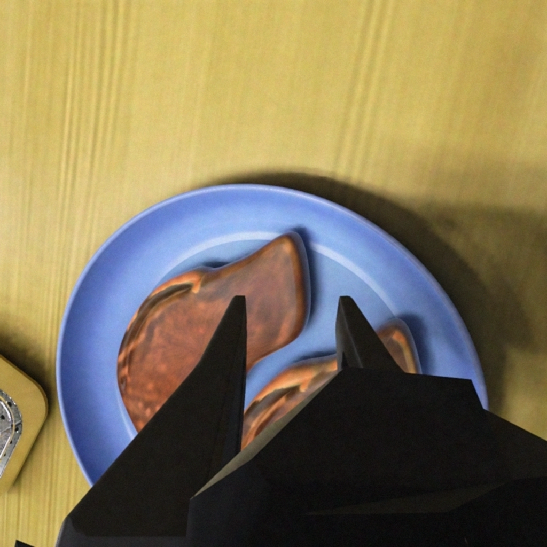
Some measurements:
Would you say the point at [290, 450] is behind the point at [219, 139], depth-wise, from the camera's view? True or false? False
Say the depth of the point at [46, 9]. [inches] 10.4 inches
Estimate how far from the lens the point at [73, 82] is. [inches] 10.5 inches
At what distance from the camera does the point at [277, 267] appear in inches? 9.1 inches
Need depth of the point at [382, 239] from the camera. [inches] 8.5 inches
